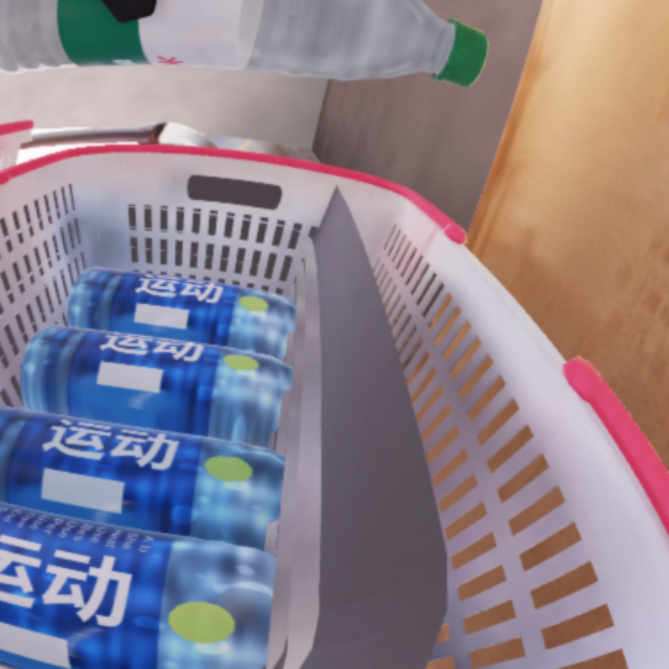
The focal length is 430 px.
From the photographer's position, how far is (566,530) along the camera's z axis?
19.1cm

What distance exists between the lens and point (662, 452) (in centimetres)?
14.7

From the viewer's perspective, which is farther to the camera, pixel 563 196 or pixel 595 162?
pixel 563 196

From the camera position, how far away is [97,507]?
15.6 centimetres

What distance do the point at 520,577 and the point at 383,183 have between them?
1.070 feet

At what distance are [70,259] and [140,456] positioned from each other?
0.214 metres

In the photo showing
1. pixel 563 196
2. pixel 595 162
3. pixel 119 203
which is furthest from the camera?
pixel 119 203

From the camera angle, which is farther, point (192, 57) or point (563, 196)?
point (563, 196)

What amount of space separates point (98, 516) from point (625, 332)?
268 mm

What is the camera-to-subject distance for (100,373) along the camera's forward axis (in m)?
0.230

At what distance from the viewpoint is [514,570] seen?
115mm

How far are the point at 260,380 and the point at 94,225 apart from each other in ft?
0.740

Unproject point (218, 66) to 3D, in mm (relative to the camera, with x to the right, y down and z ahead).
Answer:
(-47, -120, 160)

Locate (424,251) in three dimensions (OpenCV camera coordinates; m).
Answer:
(0.059, -0.055, 0.275)

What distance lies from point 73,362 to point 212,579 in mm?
173

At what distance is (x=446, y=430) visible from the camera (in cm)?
18.6

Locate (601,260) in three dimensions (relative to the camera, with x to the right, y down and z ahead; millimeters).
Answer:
(150, -47, 211)

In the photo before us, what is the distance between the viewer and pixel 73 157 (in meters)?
0.300

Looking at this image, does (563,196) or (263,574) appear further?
(563,196)

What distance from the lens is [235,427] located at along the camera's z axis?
246mm

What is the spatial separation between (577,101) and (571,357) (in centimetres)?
17.6

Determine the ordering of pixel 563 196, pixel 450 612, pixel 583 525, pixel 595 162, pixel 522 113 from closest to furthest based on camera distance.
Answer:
pixel 583 525
pixel 450 612
pixel 595 162
pixel 563 196
pixel 522 113

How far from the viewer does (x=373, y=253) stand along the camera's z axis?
36.4 centimetres
